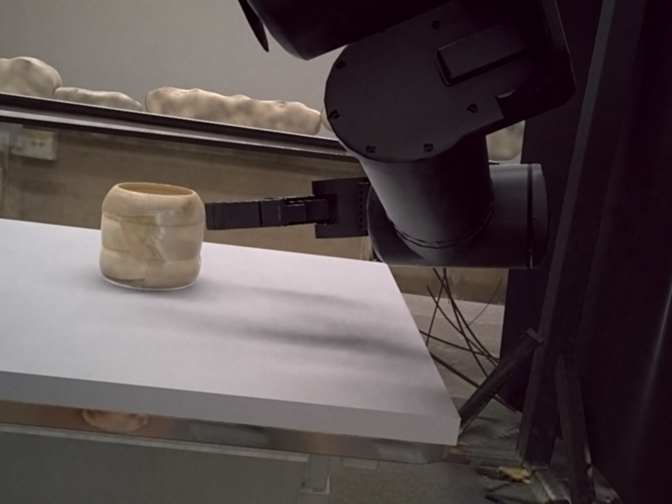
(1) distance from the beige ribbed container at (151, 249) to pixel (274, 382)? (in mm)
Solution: approximately 247mm
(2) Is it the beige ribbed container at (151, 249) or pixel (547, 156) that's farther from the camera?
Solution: pixel (547, 156)
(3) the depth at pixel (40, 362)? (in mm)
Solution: approximately 505mm
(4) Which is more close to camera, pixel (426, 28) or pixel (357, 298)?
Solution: pixel (426, 28)
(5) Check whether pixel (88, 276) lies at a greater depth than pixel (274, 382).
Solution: yes
